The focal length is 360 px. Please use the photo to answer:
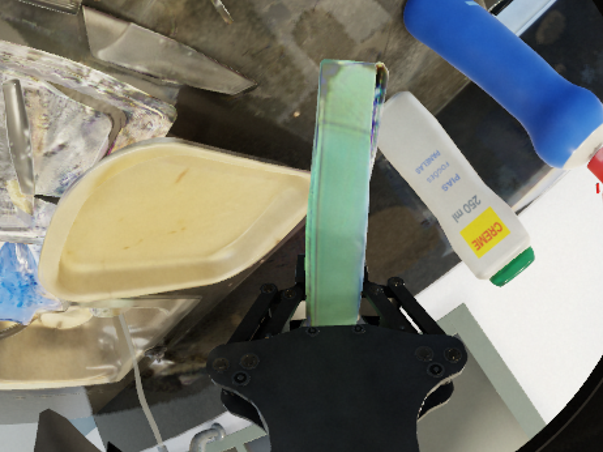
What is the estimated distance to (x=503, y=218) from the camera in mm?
308

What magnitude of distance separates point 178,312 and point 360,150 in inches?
24.05

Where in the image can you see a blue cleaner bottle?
(484, 43)

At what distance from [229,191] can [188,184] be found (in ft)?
0.204

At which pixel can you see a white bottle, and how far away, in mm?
(480, 233), 321 mm

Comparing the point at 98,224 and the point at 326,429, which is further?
the point at 98,224

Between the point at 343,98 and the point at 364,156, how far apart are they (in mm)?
21

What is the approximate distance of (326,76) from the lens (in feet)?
0.370

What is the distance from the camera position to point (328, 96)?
11.5cm

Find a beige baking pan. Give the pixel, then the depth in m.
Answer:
[234, 212], 0.439 m

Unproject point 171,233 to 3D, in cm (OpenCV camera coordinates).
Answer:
(-14.8, 1.0, 39.3)

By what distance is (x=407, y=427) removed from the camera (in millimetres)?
92

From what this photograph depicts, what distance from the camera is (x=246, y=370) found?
0.375 ft

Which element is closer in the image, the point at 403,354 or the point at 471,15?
the point at 403,354

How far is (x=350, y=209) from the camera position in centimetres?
12.9

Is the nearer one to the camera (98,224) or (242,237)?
(98,224)

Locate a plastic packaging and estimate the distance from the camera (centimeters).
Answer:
(24,293), 31.1 centimeters

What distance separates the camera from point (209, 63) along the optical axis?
0.853 ft

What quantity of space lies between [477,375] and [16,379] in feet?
3.065

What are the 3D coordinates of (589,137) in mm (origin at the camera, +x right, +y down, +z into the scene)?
(193, -55, 181)

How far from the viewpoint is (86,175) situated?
20.7cm

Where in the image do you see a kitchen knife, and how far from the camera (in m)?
(112, 38), 0.204 m
